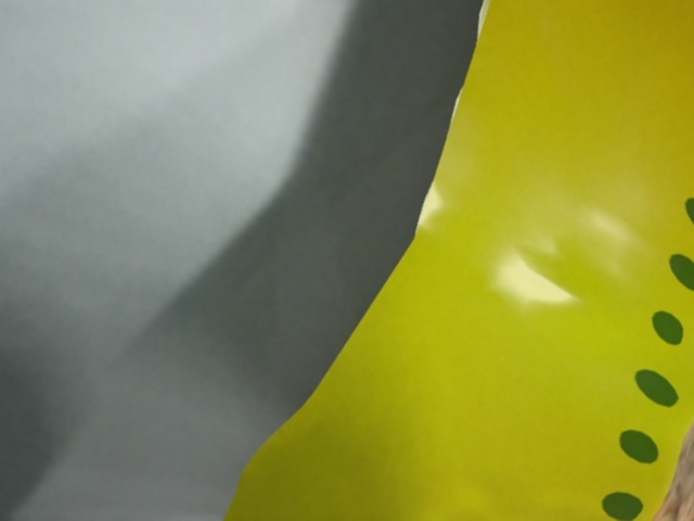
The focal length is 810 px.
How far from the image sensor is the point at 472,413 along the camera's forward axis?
0.378 feet

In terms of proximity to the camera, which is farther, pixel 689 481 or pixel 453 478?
pixel 689 481

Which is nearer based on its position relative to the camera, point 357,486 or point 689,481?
point 357,486

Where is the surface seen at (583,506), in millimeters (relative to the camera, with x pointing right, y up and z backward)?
(38, -39, -129)

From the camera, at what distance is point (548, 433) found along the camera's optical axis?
0.405 ft

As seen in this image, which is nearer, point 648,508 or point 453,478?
point 453,478

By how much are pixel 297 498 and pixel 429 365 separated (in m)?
0.026

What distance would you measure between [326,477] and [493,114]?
2.13 inches

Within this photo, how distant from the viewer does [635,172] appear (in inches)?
5.07

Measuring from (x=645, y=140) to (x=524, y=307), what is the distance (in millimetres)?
35

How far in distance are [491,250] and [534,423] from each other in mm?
28

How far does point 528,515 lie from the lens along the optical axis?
0.403 ft

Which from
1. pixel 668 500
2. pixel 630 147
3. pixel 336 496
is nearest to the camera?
pixel 336 496

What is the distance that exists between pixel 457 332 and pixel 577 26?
0.050 m

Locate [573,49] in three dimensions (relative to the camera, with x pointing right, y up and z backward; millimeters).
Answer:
(34, 32, -121)

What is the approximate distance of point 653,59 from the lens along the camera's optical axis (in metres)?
0.128

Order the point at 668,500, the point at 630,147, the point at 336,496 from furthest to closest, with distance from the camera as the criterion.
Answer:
the point at 668,500 → the point at 630,147 → the point at 336,496

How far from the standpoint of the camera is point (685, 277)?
13.6cm

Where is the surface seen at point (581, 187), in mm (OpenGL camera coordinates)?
(36, 11, -124)

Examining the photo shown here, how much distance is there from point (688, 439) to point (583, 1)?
0.080 m

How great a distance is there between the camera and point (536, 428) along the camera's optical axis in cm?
12.2

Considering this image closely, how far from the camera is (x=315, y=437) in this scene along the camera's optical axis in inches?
3.82

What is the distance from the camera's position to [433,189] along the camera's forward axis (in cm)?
10.9
